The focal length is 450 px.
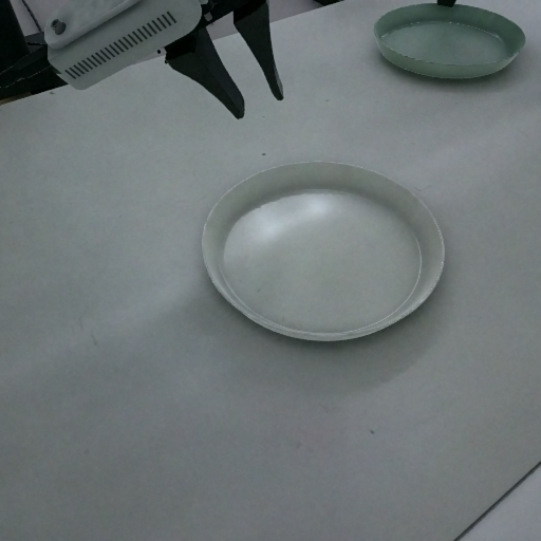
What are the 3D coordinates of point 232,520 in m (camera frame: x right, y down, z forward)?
(-0.020, 0.135, 0.245)

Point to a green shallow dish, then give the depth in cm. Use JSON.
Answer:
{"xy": [490, 44], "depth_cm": 58.8}

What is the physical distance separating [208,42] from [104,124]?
0.737ft

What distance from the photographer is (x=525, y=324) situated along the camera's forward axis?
12.56 inches

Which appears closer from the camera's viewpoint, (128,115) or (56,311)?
(56,311)

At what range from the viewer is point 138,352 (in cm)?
31.4

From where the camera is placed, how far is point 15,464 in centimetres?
26.7

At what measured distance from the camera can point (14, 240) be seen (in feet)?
1.272

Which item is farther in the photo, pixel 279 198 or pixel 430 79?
pixel 430 79

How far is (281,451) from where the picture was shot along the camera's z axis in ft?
0.878

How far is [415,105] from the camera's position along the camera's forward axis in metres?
0.507

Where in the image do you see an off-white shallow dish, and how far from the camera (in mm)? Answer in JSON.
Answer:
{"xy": [272, 241], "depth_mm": 372}

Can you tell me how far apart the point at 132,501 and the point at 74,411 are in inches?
2.78

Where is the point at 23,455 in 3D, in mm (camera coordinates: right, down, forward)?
(-147, 111, 270)

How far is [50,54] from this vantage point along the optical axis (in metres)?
0.235

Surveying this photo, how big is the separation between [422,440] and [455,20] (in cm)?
60.3

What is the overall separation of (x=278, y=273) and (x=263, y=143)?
0.179m

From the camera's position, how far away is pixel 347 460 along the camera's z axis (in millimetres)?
264

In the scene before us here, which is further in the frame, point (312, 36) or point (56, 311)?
point (312, 36)
